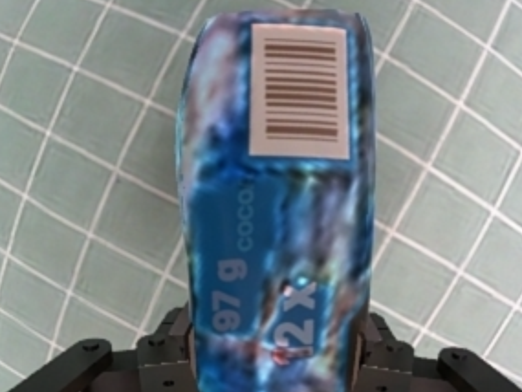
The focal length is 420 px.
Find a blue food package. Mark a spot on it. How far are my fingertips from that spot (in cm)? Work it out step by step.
Where the fingertips would meet: at (275, 325), depth ≈ 15.5 cm
Blue food package: at (279, 76), depth ≈ 10.5 cm
Ahead = object depth - fingertip depth = 10.5 - 15.5 = -5.0 cm
Right of the fingertips ≈ 0.2 cm
Down from the fingertips ≈ -7.5 cm
Distance = √(ahead² + right² + down²) = √((-5.0)² + 0.2² + (-7.5)²) = 9.0 cm
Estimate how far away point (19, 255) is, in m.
0.212
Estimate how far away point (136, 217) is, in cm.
20.9
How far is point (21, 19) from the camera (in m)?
0.182
